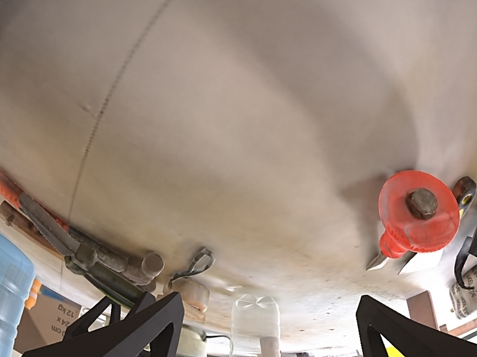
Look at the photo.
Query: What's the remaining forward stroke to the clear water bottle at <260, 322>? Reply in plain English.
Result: I'd say 172 millimeters.
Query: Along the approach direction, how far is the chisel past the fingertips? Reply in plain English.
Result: Approximately 64 millimeters.
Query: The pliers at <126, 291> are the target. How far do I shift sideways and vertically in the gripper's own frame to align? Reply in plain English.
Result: To center the pliers at <126, 291> on the tool axis, the gripper moves 132 millimeters to the left and 62 millimeters down.
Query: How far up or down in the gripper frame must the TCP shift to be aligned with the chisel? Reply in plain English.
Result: I'd say 4 millimeters up.
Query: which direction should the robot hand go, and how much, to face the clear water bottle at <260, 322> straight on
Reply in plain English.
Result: 14 millimeters to the left and 213 millimeters down, then it's aligned.
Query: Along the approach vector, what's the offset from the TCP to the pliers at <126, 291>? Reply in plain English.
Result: The pliers are 63 millimeters ahead.
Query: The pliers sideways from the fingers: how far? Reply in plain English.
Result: It comes to 132 millimeters to the left.
